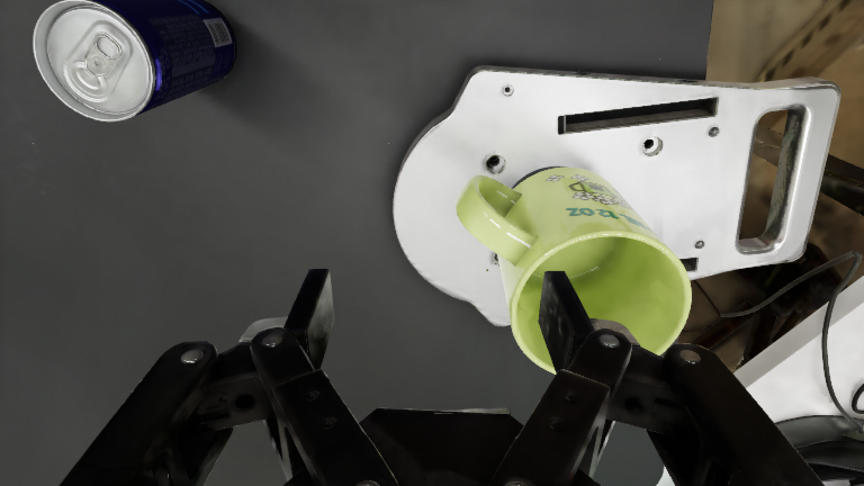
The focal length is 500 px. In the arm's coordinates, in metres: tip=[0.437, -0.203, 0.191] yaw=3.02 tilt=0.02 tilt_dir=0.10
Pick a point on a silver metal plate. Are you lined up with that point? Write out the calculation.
Silver metal plate: pixel (710, 176)
Where the gripper would land: (439, 154)
Offset right in the picture ~ 0.177 m
Offset up in the picture ~ -0.015 m
Picture right, in the arm's axes = (cos(yaw), sin(yaw)) = (cos(3.02), sin(3.02)) = (-0.993, 0.121)
Picture up, in the arm's axes = (-sin(yaw), cos(yaw)) = (-0.121, -0.993)
Move = offset right * picture right + offset up * picture up = 0.177 * (-0.993, 0.121) + (-0.015) * (-0.121, -0.993) = (-0.174, 0.036) m
New position = tip + move = (0.437, -0.203) + (-0.174, 0.036) = (0.263, -0.167) m
Length of the move = sqrt((-0.174)**2 + 0.036**2) = 0.178 m
Lined up (within 0.02 m)? 0.178 >= 0.02, so no
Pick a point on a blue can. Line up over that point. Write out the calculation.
Blue can: pixel (105, 80)
Where the gripper would land: (439, 154)
Offset right in the picture ~ -0.154 m
Offset up in the picture ~ 0.058 m
Picture right, in the arm's axes = (cos(yaw), sin(yaw)) = (cos(3.02), sin(3.02)) = (-0.993, 0.121)
Picture up, in the arm's axes = (-sin(yaw), cos(yaw)) = (-0.121, -0.993)
Move = offset right * picture right + offset up * picture up = -0.154 * (-0.993, 0.121) + 0.058 * (-0.121, -0.993) = (0.146, -0.076) m
New position = tip + move = (0.437, -0.203) + (0.146, -0.076) = (0.583, -0.279) m
Length of the move = sqrt(0.146**2 + (-0.076)**2) = 0.165 m
Lined up before the move (within 0.02 m)? 0.165 >= 0.02, so no
